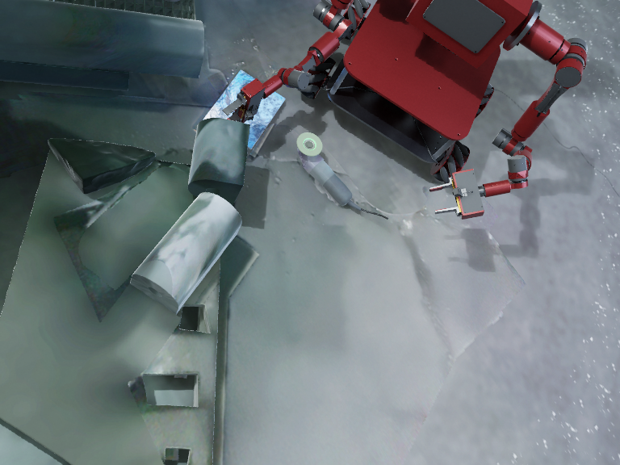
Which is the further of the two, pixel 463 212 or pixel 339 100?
pixel 339 100

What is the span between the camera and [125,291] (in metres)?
1.712

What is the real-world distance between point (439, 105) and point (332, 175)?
0.474 metres

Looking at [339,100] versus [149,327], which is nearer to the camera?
[149,327]

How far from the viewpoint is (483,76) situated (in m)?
2.195

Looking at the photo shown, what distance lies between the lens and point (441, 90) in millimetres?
2097

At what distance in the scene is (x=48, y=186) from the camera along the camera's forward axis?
1.751 metres

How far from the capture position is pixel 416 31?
2.163m

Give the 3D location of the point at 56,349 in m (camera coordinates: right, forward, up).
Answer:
(-0.696, 1.600, -0.320)

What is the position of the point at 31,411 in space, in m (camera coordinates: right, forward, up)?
(-0.729, 1.529, -0.468)

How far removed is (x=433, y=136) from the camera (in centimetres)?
224.2

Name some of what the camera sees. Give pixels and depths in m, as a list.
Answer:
- grey-green block (223, 159): 1.790 m
- dark green wedge (127, 160): 1.758 m

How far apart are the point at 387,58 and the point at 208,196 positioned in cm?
85.6

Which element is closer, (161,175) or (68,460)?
(68,460)

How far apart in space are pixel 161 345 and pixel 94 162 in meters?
0.577

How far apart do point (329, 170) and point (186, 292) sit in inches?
30.37

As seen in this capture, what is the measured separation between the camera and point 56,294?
1.651 m

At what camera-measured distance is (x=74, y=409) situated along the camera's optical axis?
5.124 feet
